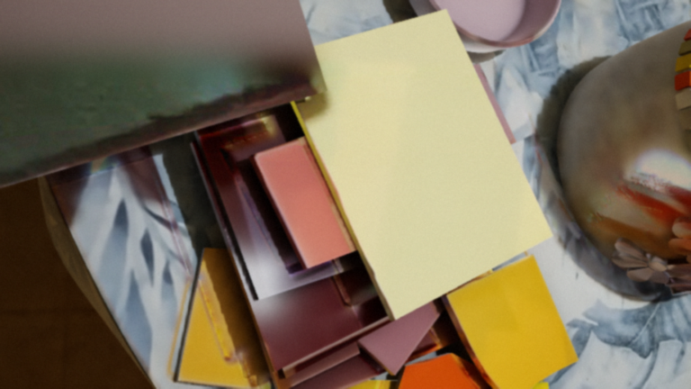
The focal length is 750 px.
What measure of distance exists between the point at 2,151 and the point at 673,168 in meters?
0.34

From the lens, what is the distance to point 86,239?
37.5cm

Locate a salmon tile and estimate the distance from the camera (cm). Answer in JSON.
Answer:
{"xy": [309, 190], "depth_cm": 37.7}

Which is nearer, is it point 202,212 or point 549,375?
point 202,212

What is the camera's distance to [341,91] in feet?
1.29

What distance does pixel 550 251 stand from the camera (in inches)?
19.11

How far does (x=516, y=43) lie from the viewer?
461 mm

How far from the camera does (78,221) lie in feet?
1.23

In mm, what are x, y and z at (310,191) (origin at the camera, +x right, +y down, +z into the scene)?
(-17, -2, 378)

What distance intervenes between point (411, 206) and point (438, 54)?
9.2 centimetres

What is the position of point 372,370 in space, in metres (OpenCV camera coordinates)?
(0.015, 0.097, 0.412)

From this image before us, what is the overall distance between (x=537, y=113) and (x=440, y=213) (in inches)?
5.61

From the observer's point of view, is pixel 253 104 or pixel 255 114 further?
pixel 255 114

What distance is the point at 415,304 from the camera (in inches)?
15.09

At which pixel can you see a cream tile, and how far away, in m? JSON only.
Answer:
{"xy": [453, 192], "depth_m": 0.408}

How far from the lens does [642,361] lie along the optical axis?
499 mm

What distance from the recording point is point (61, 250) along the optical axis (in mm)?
466

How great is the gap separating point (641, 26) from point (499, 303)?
0.26 meters
